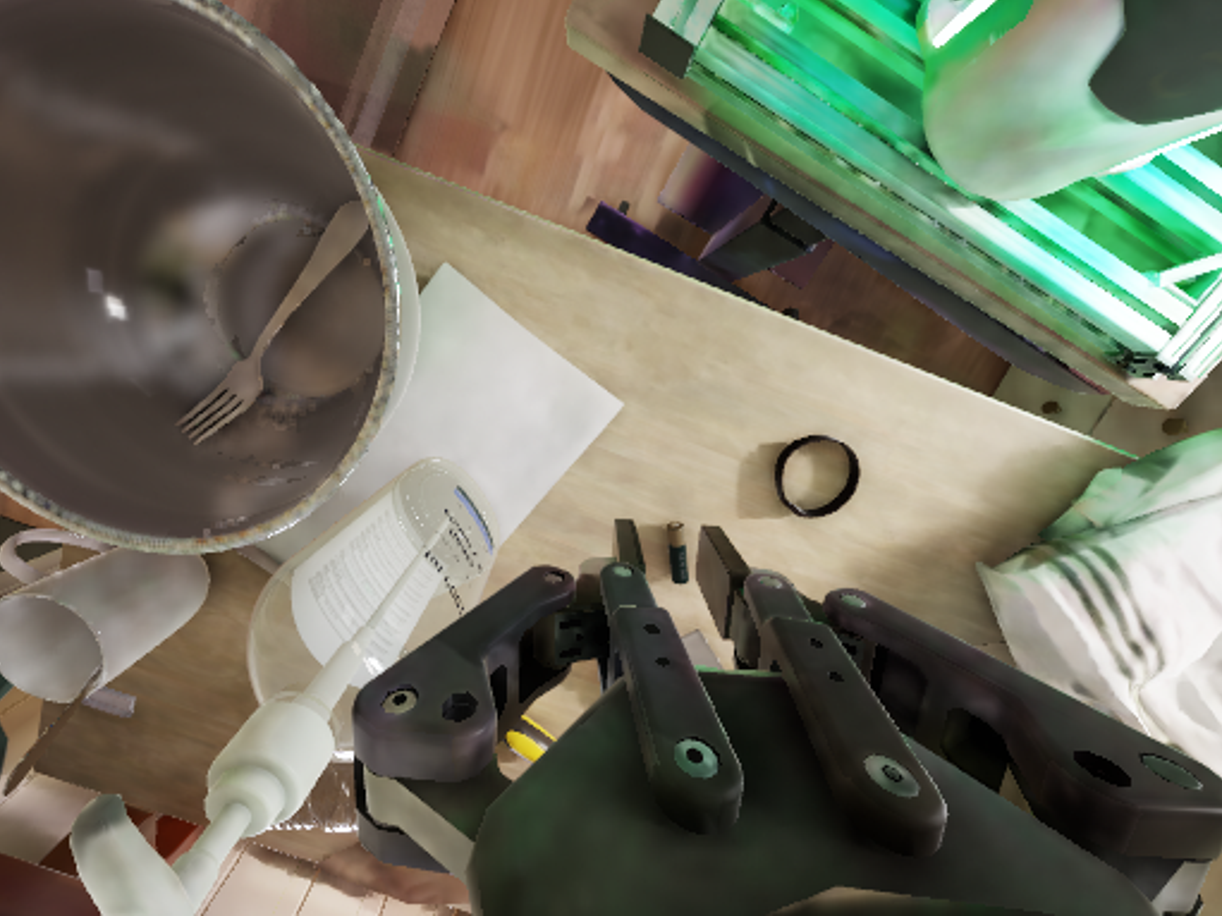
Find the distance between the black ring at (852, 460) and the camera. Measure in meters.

0.336 m.

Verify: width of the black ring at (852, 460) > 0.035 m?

Yes.

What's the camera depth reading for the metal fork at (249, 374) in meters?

0.312 m.

